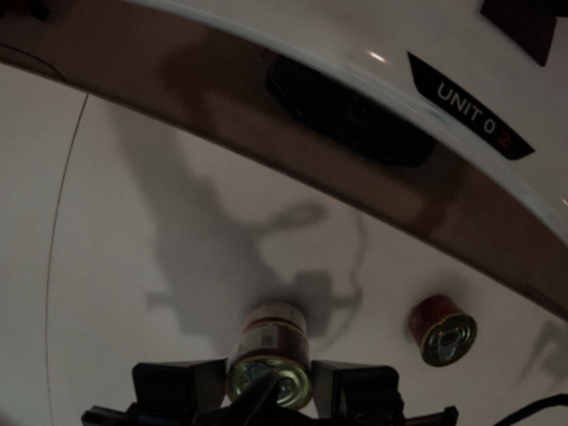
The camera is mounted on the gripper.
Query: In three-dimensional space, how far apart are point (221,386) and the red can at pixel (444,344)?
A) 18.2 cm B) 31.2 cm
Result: A
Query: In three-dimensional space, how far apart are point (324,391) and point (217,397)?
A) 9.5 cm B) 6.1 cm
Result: B
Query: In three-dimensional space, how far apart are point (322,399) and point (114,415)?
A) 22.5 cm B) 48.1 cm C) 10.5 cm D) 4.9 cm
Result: C
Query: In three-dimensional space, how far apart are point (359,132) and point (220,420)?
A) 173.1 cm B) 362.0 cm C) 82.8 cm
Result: C
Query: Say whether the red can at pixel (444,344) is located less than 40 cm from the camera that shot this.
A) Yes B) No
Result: A
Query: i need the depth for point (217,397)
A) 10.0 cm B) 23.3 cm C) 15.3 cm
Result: C
